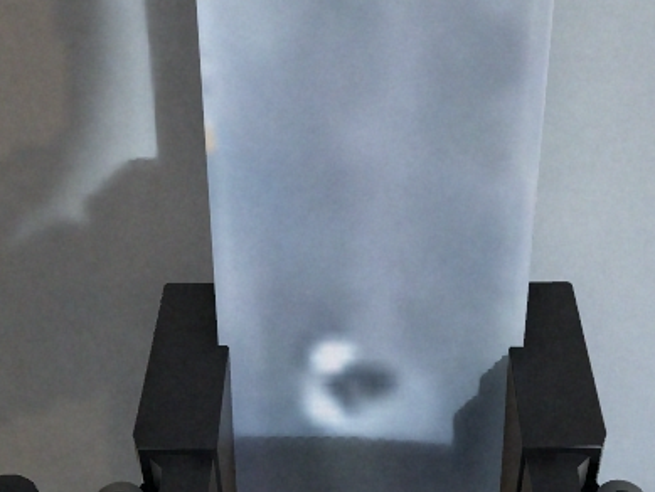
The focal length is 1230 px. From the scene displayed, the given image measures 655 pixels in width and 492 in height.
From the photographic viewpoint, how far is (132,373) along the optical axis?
17.3 centimetres

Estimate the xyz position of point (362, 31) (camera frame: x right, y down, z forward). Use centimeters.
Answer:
(0.3, -1.8, 10.3)

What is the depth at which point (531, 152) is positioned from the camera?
0.108 metres

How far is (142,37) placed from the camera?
5.91 inches

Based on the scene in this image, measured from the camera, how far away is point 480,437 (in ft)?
0.402

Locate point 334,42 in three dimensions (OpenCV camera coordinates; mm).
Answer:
(1, -17, 104)

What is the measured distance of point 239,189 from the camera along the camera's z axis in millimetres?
110

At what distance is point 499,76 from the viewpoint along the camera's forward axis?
10.5 cm

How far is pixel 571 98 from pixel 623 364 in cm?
4.1

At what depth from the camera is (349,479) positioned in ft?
0.411

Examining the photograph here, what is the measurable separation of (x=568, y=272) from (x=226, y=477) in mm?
66

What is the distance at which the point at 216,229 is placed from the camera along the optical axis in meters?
0.112

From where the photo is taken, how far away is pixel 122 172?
15.8 centimetres

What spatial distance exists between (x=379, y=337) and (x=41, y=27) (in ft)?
0.204

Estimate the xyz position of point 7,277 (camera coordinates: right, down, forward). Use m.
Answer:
(-0.043, 0.004, 0.166)

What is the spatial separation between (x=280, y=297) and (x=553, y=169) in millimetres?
55

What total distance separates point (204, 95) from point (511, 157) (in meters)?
0.027
